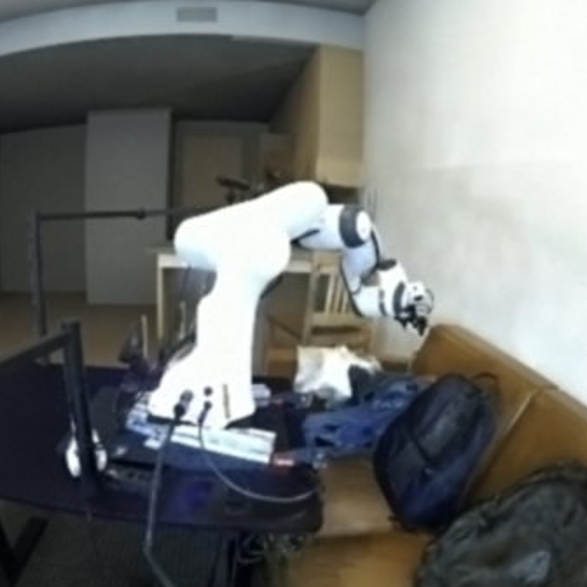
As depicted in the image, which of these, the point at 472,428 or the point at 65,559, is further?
the point at 65,559

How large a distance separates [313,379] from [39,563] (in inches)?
47.90

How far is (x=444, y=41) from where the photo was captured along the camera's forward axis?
148.4cm

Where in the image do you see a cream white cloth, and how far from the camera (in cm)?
(324,369), 137.7 cm

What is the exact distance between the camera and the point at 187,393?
70.6 cm

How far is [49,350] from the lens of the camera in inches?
17.41

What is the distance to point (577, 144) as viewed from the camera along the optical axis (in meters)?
0.883

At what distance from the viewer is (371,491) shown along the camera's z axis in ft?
3.430

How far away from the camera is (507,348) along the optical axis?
119.6 centimetres

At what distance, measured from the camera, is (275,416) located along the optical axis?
87.2 centimetres

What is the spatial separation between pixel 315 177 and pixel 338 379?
1.688 m

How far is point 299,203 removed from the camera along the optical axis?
2.652 feet

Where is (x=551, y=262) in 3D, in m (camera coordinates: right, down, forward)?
(0.768, -0.111, 1.019)

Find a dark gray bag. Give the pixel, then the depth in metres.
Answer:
[488,556], 0.658 metres

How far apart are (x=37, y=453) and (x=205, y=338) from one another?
41.0 cm

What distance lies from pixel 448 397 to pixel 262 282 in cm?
67.8

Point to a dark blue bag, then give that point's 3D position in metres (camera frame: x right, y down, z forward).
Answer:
[414, 455], at (0.347, 0.427, 0.998)

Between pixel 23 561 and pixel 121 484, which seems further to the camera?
pixel 23 561

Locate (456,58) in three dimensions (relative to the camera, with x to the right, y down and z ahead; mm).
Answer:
(729, -1002, 1419)
